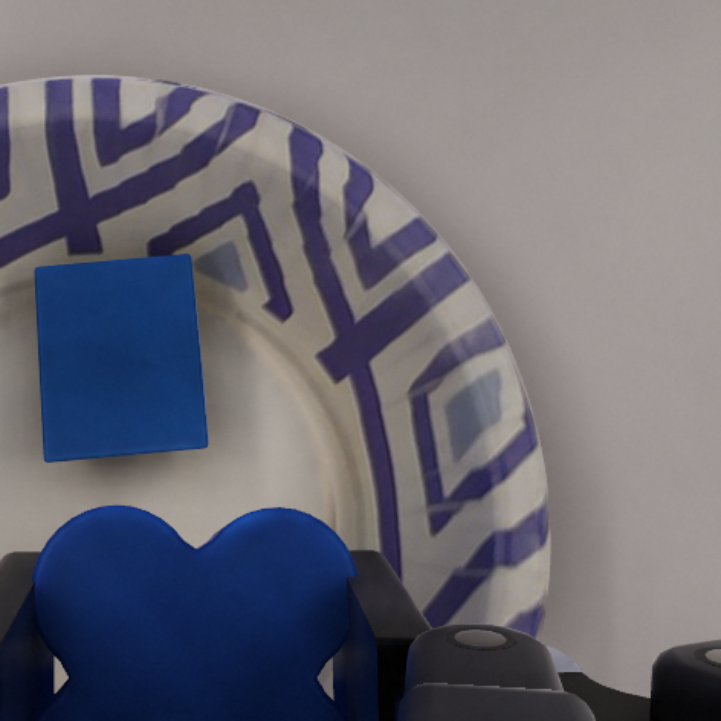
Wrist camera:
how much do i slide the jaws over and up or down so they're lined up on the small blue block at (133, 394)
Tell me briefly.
I'd say 12 millimetres left and 25 millimetres up.

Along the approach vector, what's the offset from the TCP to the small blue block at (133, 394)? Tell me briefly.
I'd say 61 millimetres.

